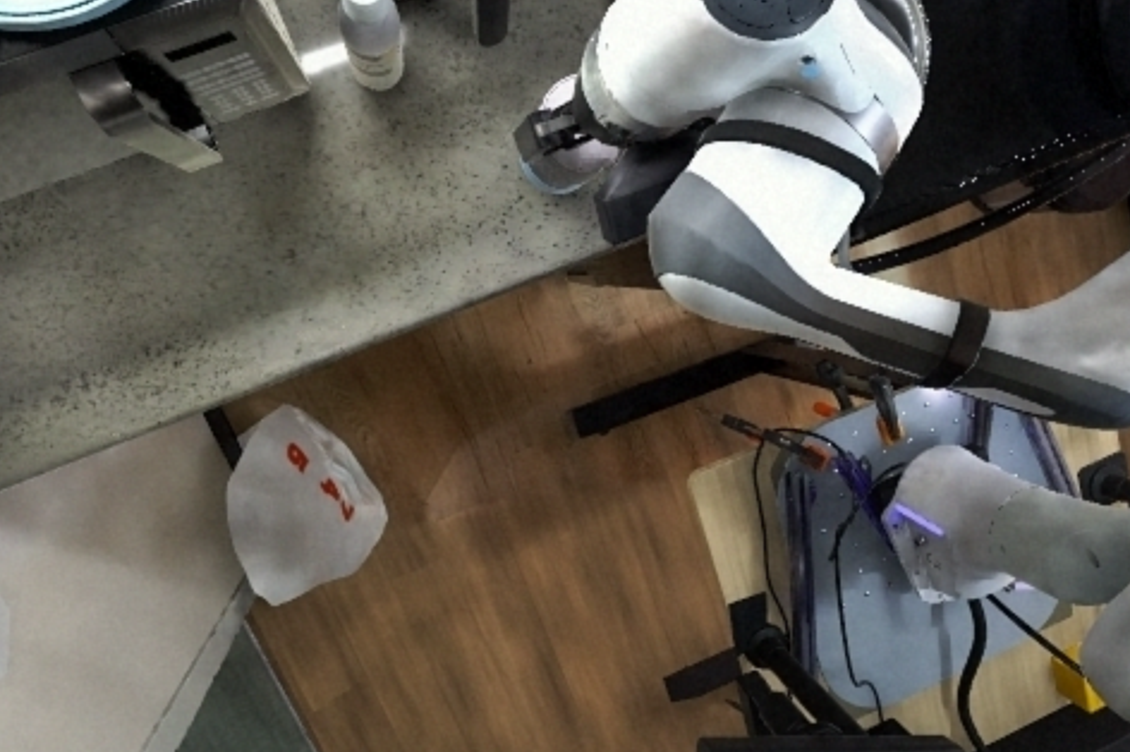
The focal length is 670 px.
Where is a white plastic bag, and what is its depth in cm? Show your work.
Position in the image: (298, 475)
Edge pixels: (261, 421), (334, 579)
Apparent size = √((334 − 261)² + (579 − 421)²) = 174 px
True size ≈ 35.5 cm
Depth = focal length × true size / apparent size = 670 × 35.5 / 174 = 136.7 cm
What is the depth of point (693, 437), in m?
1.790
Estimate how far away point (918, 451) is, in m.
0.968
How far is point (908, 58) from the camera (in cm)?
35.3
